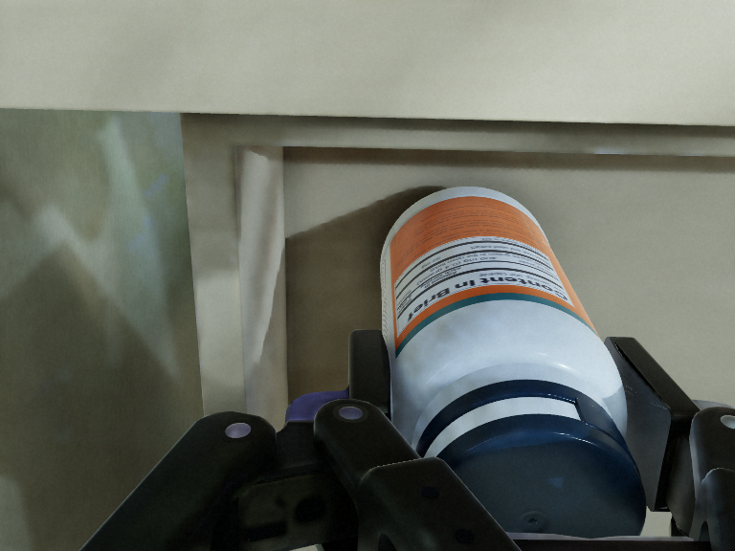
- For this image, determine the depth of the spot at pixel x=33, y=40. In millimetres, please.
- 92 millimetres.
- What is the depth value of the spot at pixel x=77, y=520? In millimetres, please.
- 409 millimetres.
- What's the z-distance of the spot at pixel x=313, y=264 from the camera? In millimetres, please.
- 228 millimetres.
- Of the spot at pixel x=321, y=211 and the spot at pixel x=50, y=530, which has the smaller depth?
- The spot at pixel x=321, y=211.
- Which sits further from the lens, the spot at pixel x=71, y=92 or the spot at pixel x=76, y=295?
- The spot at pixel x=76, y=295.
